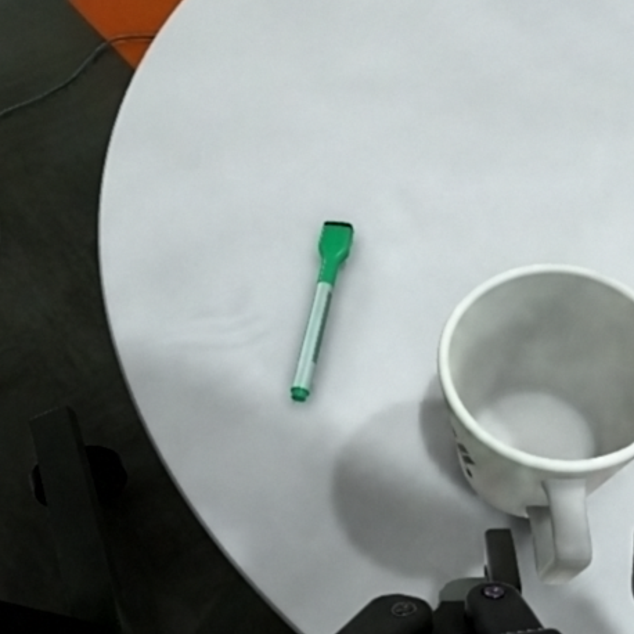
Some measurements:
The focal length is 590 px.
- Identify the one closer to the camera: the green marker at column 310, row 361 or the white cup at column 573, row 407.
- the white cup
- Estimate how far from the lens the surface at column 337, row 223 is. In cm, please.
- 38.8 cm
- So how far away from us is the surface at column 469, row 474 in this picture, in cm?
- 25.7 cm
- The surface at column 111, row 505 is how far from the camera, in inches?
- 44.6 in
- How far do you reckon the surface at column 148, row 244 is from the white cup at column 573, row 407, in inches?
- 11.0 in
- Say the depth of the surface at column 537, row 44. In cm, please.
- 48.3 cm
